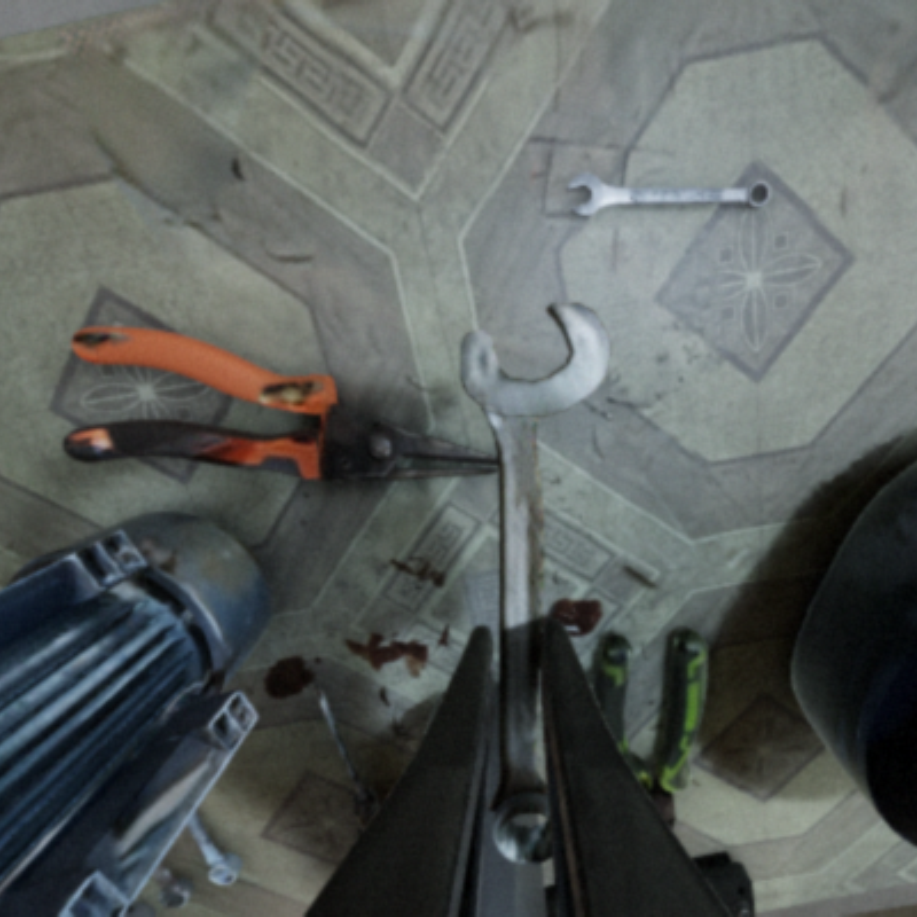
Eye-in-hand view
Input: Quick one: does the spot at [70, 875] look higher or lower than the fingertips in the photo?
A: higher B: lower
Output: B
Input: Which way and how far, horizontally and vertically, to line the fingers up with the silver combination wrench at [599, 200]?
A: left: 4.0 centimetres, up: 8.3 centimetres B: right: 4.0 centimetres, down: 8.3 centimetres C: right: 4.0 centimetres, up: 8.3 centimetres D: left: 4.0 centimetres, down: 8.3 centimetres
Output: C
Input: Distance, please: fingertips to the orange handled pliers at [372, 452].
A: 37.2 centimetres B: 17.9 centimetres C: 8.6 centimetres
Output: B
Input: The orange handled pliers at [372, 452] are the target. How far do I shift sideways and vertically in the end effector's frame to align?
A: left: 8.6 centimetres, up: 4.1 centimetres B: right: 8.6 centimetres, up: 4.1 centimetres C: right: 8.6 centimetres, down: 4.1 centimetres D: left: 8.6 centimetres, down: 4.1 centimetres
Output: D
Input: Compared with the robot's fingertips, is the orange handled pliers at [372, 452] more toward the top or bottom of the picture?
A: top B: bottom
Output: A
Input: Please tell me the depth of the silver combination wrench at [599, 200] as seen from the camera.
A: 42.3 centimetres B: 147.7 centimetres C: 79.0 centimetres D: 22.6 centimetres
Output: D
